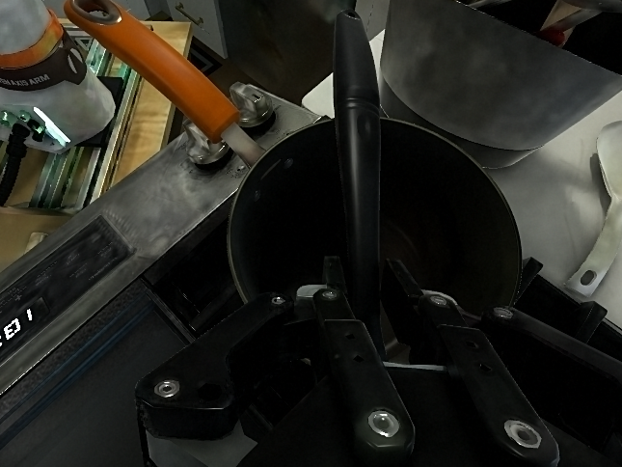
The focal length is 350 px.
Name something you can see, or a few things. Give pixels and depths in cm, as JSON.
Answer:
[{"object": "range knob", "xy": [257, 108], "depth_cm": 38.1}]

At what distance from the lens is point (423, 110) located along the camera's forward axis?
0.37 m

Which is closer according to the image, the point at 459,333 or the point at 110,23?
the point at 459,333

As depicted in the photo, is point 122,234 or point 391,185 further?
point 122,234

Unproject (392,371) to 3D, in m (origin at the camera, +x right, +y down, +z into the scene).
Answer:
(0.020, 0.036, 0.093)

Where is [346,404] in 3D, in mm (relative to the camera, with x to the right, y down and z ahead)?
(7, 35, 73)

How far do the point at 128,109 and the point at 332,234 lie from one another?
1.734 ft

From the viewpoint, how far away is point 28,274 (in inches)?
13.14

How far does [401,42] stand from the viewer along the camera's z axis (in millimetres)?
339

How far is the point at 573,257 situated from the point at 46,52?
68.6cm

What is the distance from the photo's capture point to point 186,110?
215 millimetres

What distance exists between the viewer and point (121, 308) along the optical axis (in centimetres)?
28.5

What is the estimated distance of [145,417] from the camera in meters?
0.07

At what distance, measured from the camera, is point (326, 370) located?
3.92 inches

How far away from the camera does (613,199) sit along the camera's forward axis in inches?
14.83

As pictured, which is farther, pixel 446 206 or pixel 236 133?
pixel 446 206

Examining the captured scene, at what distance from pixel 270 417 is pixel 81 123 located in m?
0.55

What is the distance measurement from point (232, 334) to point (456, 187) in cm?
20.4
